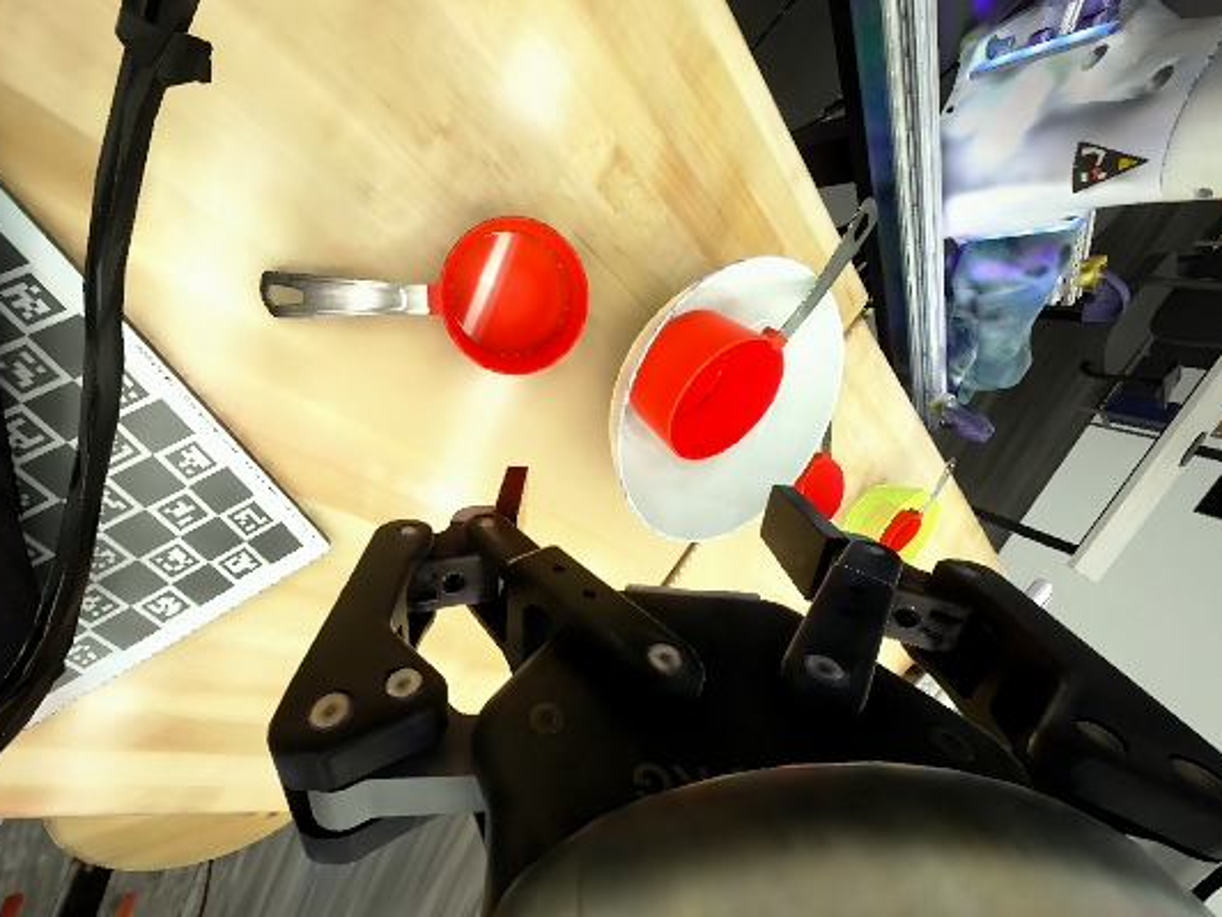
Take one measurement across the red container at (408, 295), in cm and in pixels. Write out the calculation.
Actual span ≈ 15.7 cm
Edge pixels: (260, 295), (587, 295)
Span in pixels = 587 - 260 = 327 px
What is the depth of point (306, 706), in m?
0.063
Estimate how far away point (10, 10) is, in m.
0.146
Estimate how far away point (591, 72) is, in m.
0.227
